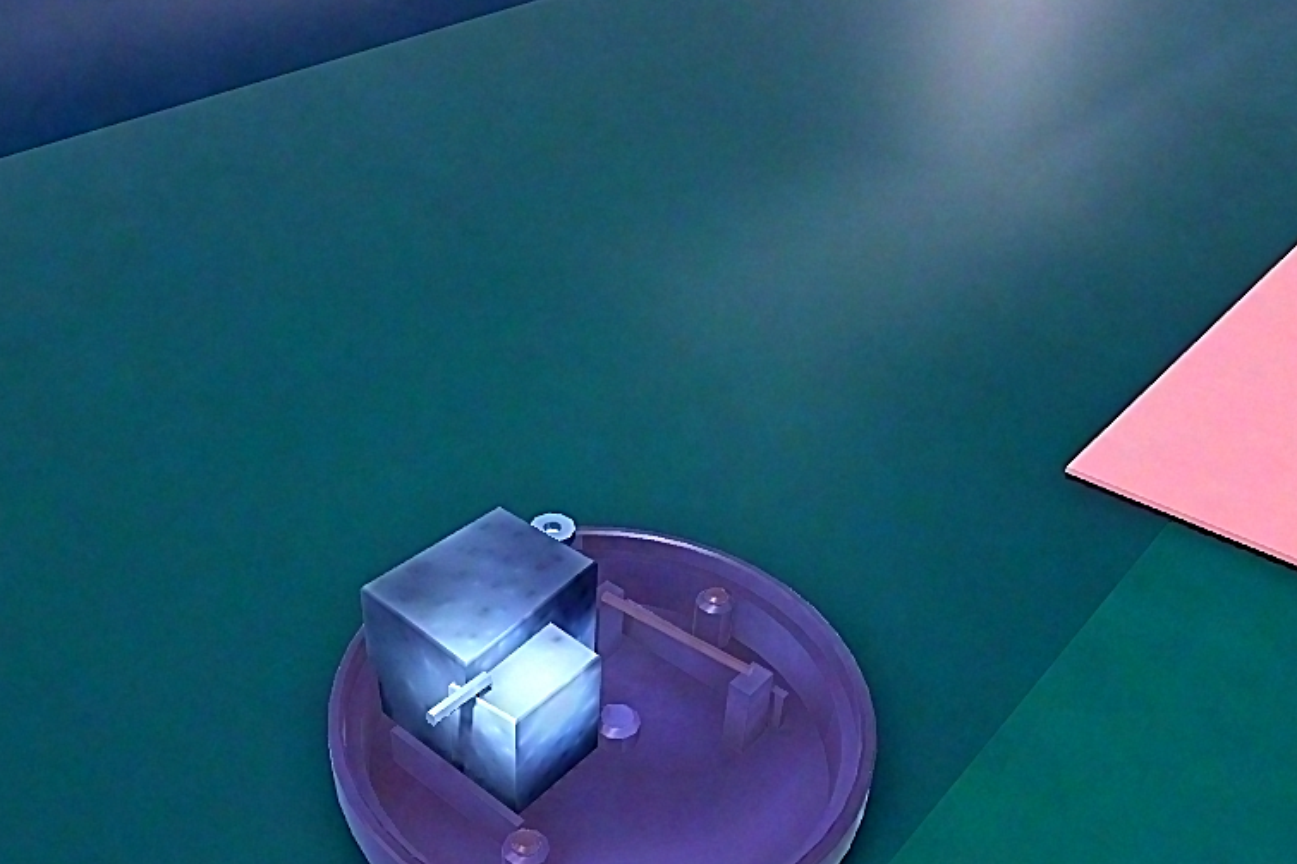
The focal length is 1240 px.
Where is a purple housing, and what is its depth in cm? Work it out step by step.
Pixel: (517, 741)
Edges: (328, 703), (863, 810)
Size in the image = sqrt((863 - 328)^2 + (810 - 703)^2) = 546 px
Actual size ≈ 6.2 cm
Depth = focal length * actual size / size in the image = 1240 * 6.2 / 546 = 14.1 cm
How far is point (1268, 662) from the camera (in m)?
0.177
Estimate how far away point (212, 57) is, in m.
0.385
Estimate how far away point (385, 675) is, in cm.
15.3
